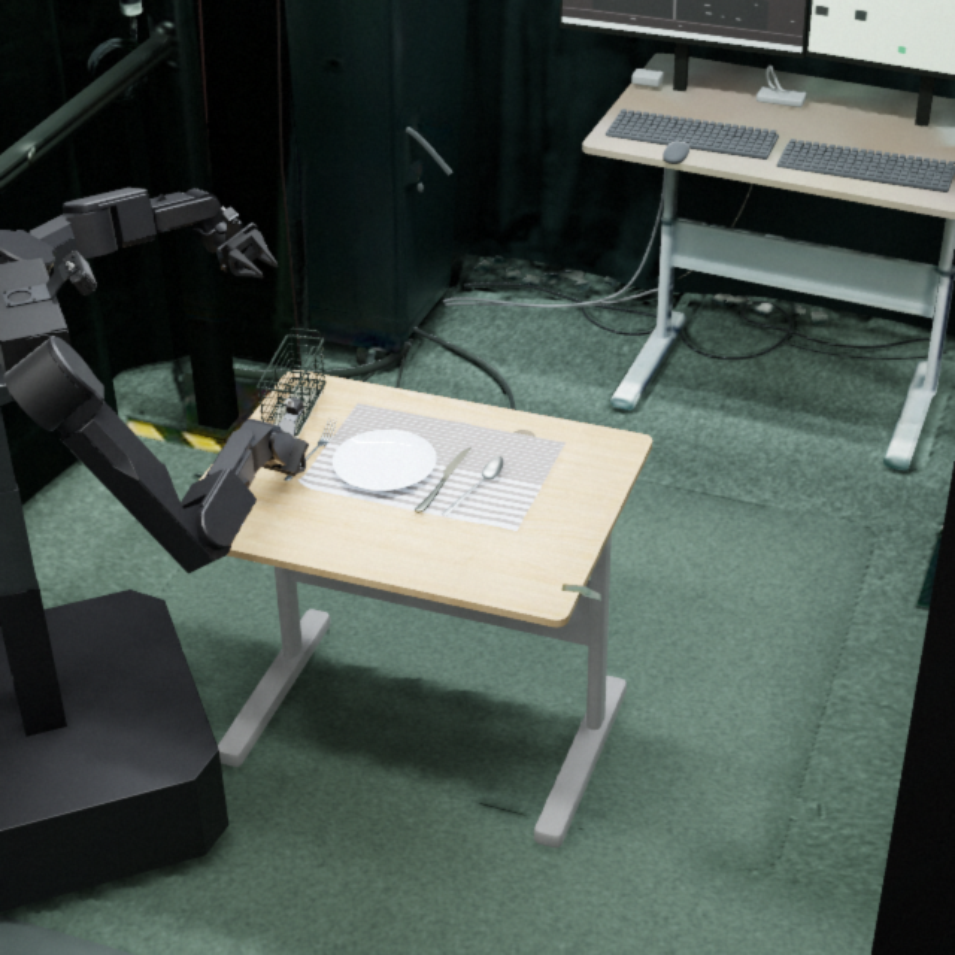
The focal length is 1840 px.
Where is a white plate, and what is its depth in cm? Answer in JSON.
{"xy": [397, 470], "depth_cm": 357.6}
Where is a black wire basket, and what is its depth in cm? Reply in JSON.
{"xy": [312, 397], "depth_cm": 378.3}
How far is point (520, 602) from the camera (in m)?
3.26
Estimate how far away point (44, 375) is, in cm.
296.3
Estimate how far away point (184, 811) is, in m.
3.52
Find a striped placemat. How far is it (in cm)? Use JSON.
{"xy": [536, 455], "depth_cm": 361.5}
